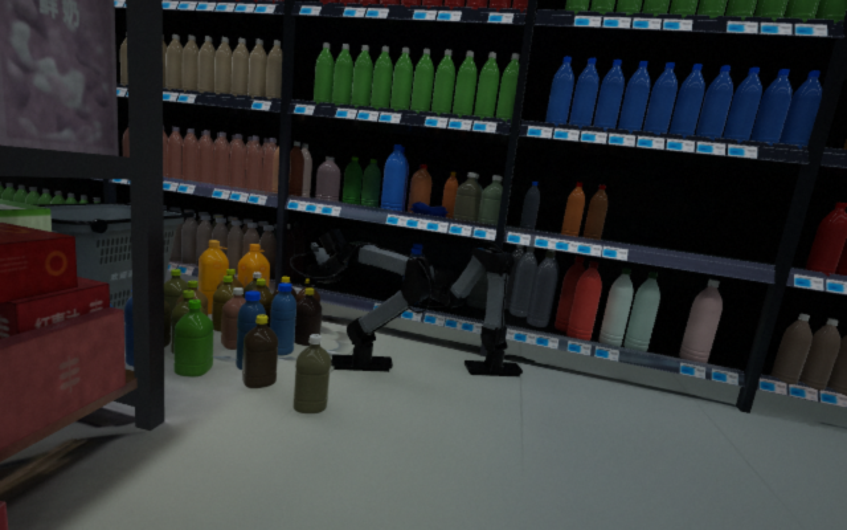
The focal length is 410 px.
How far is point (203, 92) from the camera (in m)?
1.686
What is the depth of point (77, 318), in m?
0.767
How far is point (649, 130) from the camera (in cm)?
133.5
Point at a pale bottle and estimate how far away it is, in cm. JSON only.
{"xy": [324, 184], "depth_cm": 174.2}
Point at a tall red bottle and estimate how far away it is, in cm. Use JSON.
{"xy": [586, 300], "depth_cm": 148.5}
